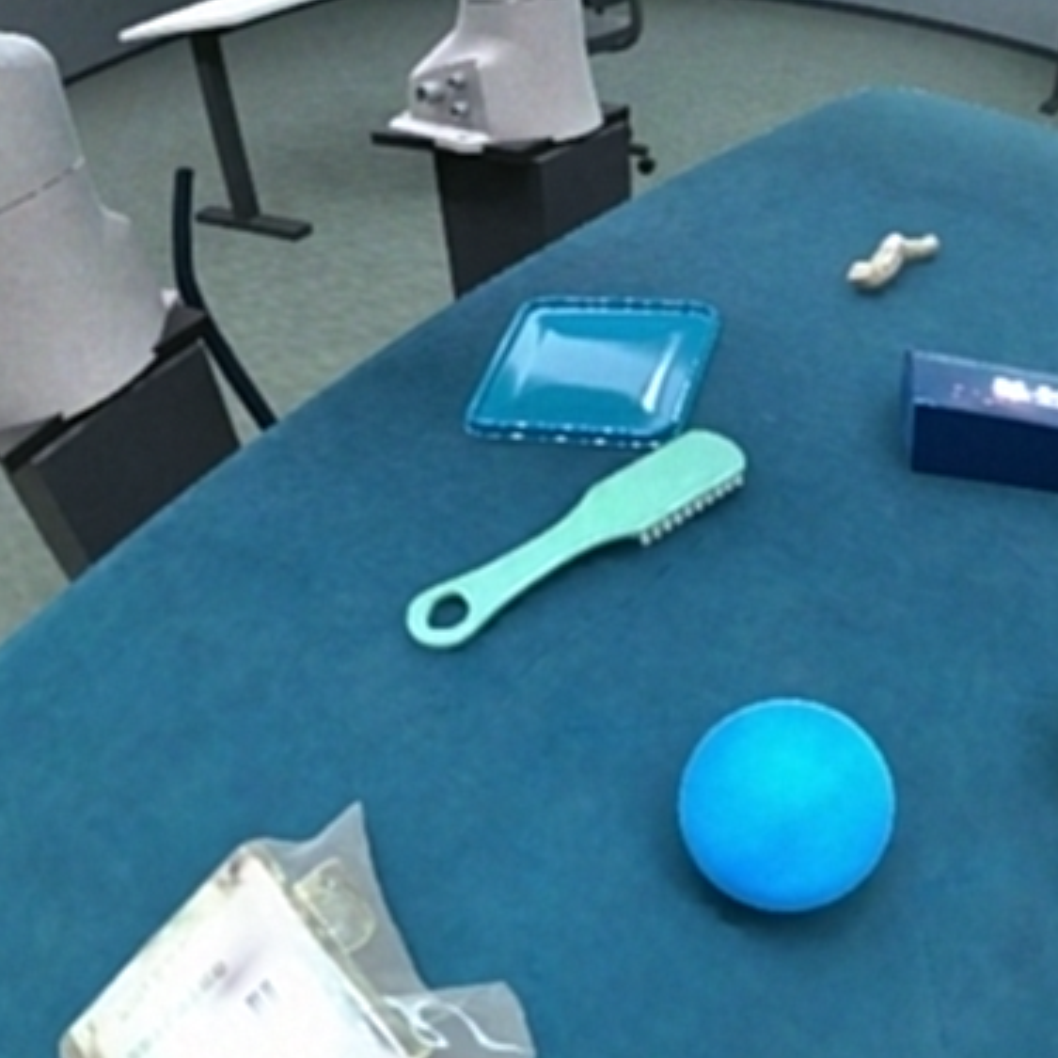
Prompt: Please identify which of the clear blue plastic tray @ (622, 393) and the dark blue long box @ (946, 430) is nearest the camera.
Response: The dark blue long box

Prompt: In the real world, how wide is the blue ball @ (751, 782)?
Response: 0.061 m

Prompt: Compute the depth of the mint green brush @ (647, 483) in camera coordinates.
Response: 0.375 m

